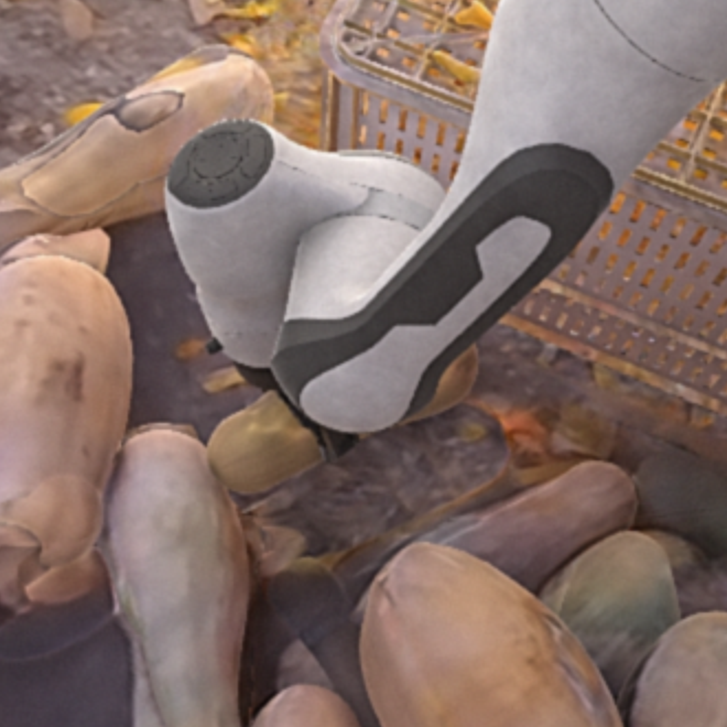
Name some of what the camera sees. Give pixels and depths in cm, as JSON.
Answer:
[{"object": "long neck squash", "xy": [153, 485], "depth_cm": 89.4}, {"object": "blemished tan squash", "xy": [468, 714], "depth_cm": 71.4}]

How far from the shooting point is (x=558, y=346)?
1038mm

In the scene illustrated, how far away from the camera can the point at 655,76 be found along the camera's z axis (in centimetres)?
49.3

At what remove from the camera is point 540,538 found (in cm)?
91.3

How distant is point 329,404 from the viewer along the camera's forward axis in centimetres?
64.4

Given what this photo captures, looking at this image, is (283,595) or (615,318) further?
(615,318)

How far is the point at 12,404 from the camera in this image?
0.88 meters

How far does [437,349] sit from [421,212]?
4.36 inches

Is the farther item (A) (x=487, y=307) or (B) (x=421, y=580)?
(B) (x=421, y=580)

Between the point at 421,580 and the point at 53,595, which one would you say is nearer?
the point at 421,580

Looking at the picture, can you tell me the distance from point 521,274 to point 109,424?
475mm

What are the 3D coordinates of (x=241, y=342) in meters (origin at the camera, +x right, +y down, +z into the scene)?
(-0.085, -0.014, 0.765)

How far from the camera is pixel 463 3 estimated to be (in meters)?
0.88

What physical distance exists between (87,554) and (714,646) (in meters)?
0.49

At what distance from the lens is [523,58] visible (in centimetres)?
51.2

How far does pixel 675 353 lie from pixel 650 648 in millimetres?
286

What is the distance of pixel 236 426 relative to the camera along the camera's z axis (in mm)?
907

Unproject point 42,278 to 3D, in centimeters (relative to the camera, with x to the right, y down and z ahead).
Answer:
(-27.4, -7.2, 93.3)
